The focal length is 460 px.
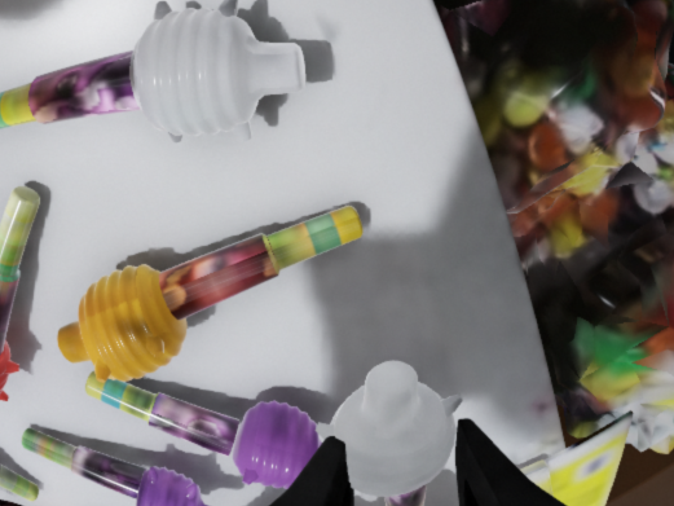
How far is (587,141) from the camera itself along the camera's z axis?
0.288m

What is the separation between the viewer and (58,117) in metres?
0.086

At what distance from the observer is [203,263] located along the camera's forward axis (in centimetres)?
10.9

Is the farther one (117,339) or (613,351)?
(613,351)

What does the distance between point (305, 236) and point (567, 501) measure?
24.3 centimetres

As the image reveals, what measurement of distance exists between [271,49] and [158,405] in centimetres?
10.9

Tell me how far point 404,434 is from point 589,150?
290 mm

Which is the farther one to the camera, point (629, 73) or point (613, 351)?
point (613, 351)

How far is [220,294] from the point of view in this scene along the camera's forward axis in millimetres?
110

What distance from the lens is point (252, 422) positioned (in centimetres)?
13.3

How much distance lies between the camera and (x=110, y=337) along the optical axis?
0.099 meters

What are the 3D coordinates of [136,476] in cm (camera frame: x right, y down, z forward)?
(-7.7, 8.0, 14.6)

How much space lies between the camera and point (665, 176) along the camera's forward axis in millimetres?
350

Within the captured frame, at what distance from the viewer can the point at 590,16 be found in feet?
0.799

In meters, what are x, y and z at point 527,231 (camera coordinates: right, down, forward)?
(0.193, -0.024, 0.440)

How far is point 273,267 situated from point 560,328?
0.385m

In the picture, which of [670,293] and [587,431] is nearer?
[670,293]
